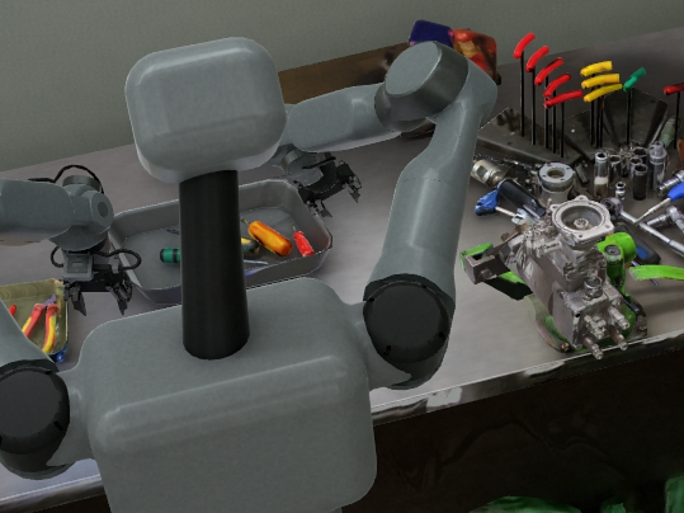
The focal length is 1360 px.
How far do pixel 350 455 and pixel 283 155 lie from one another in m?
0.600

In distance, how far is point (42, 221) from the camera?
1.834m

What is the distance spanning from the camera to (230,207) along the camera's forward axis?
1402 mm

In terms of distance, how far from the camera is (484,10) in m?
2.901

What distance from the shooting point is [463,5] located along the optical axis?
2881 millimetres

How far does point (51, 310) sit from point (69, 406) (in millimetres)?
852

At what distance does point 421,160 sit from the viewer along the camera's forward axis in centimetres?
164.6

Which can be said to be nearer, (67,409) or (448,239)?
(67,409)

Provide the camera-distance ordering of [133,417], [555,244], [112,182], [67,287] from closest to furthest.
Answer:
1. [133,417]
2. [555,244]
3. [67,287]
4. [112,182]

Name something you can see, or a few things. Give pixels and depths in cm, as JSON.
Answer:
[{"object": "silver engine pump", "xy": [562, 235], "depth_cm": 177.3}]

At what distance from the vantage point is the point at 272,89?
1.312m

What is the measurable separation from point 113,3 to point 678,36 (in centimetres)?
116.7

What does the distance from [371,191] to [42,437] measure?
3.850 feet

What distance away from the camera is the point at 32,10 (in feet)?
8.701

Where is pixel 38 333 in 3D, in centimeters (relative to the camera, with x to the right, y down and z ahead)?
(-50.9, 12.9, 230.3)

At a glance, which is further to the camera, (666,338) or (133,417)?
(666,338)

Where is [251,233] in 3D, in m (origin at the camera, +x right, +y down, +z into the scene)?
(-0.159, -0.041, 2.407)

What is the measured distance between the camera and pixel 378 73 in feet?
8.893
